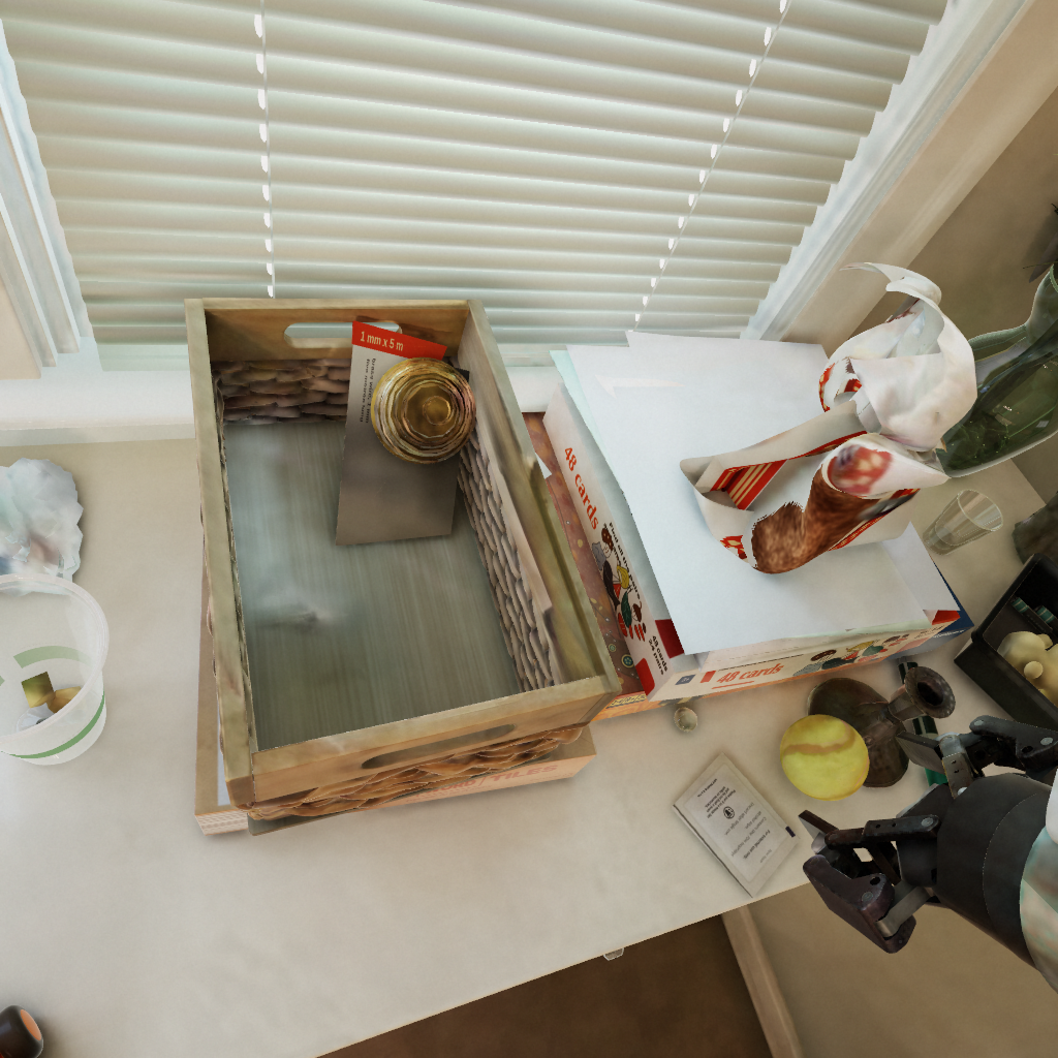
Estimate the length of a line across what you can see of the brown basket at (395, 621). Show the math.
Real span ≈ 31.8 cm
Edges: (314, 298), (436, 789)
Apparent span = sqrt((436 - 314)^2 + (789 - 298)^2) = 506 px
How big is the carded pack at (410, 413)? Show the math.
Real span ≈ 14.1 cm
Edges: (400, 539), (416, 338)
Apparent span = sqrt((416 - 400)^2 + (539 - 338)^2) = 202 px
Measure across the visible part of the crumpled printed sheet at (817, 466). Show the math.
Real span ≈ 20.2 cm
Edges: (741, 559), (944, 314)
Apparent span = sqrt((944 - 741)^2 + (559 - 314)^2) = 318 px
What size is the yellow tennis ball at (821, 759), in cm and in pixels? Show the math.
Real span ≈ 6.2 cm
Edges: (795, 786), (853, 728)
Apparent span = sqrt((853 - 795)^2 + (786 - 728)^2) = 82 px
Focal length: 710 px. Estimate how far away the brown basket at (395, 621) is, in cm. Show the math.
Depth = focal length * real span / apparent span = 710 * 31.8 / 506 = 44.6 cm
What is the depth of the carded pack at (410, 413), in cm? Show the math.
Depth = focal length * real span / apparent span = 710 * 14.1 / 202 = 49.6 cm
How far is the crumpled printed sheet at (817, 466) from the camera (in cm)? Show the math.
Depth = focal length * real span / apparent span = 710 * 20.2 / 318 = 45.1 cm
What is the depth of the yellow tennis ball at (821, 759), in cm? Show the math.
Depth = focal length * real span / apparent span = 710 * 6.2 / 82 = 53.7 cm
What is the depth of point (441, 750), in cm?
36.0
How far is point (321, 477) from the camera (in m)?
0.526
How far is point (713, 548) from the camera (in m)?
0.520
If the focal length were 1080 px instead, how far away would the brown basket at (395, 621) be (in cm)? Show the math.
Depth = focal length * real span / apparent span = 1080 * 31.8 / 506 = 67.9 cm
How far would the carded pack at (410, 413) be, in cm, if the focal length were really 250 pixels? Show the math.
Depth = focal length * real span / apparent span = 250 * 14.1 / 202 = 17.5 cm
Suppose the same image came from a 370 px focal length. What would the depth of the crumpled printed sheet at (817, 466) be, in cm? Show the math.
Depth = focal length * real span / apparent span = 370 * 20.2 / 318 = 23.5 cm
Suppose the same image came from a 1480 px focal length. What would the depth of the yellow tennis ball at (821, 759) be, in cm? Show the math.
Depth = focal length * real span / apparent span = 1480 * 6.2 / 82 = 111.9 cm
